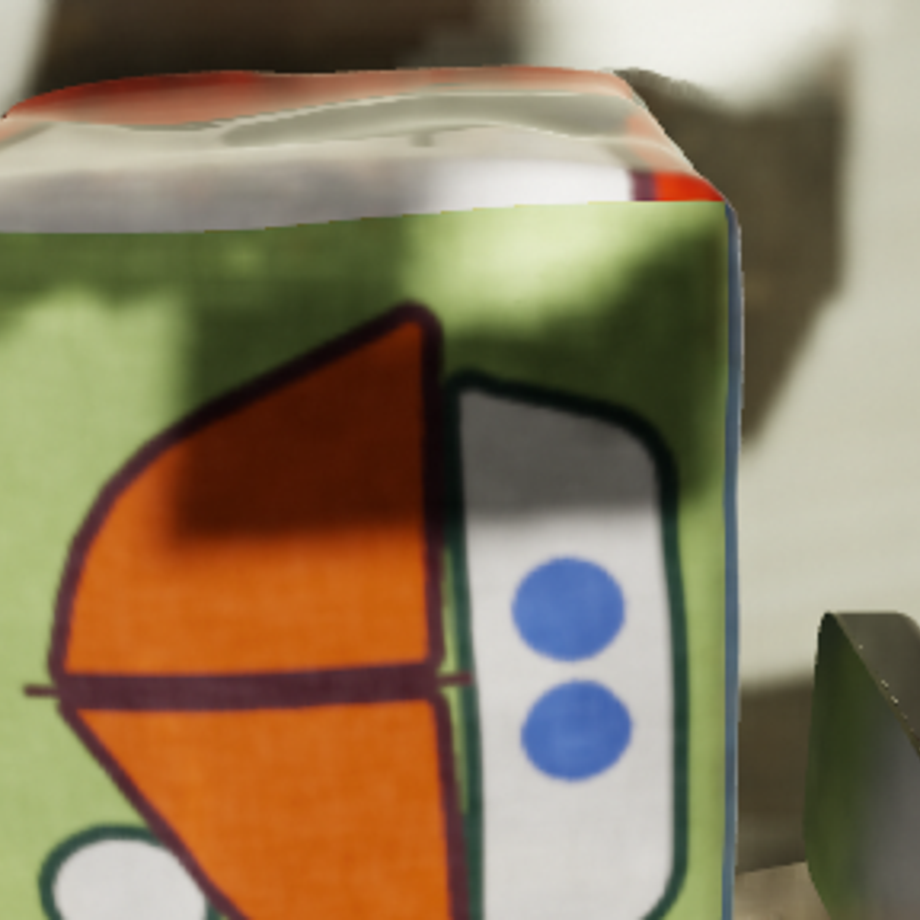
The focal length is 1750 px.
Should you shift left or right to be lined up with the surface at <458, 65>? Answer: Right.
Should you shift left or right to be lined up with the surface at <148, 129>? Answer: Left.
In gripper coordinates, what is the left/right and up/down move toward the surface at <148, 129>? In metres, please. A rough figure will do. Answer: Shift 0.01 metres left and 0.04 metres up.
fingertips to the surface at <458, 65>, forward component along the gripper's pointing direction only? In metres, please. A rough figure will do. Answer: 0.07 metres forward.
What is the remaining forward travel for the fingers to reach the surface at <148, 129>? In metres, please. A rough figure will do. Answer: Looks like 0.04 metres.
